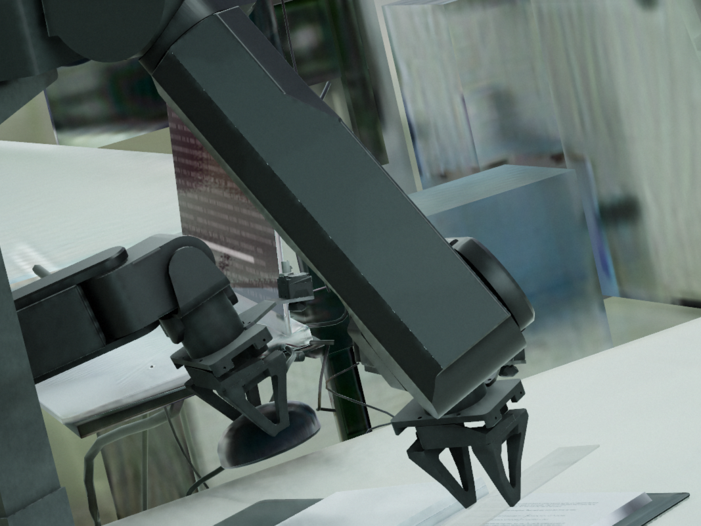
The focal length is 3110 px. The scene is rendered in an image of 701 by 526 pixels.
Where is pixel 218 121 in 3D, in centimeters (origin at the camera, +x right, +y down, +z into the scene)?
(-9.8, -10.5, 231.4)

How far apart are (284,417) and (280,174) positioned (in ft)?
1.811

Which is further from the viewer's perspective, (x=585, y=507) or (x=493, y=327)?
(x=585, y=507)

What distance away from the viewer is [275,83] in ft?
7.588

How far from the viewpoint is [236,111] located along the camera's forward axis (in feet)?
7.572

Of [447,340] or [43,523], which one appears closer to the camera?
[447,340]

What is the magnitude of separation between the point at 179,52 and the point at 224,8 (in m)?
0.057

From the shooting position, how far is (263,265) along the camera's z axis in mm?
3104

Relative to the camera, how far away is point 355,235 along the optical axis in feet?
7.474

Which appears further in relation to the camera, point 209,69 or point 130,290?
point 130,290

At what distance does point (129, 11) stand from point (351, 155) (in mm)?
206

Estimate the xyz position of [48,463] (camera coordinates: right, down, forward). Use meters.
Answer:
(-0.238, 0.158, 2.458)

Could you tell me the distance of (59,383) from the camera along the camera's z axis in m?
3.144

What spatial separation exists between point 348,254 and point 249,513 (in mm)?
751

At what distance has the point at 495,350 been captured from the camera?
227.1 cm

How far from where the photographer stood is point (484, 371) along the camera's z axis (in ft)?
7.475

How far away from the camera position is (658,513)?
265.9cm
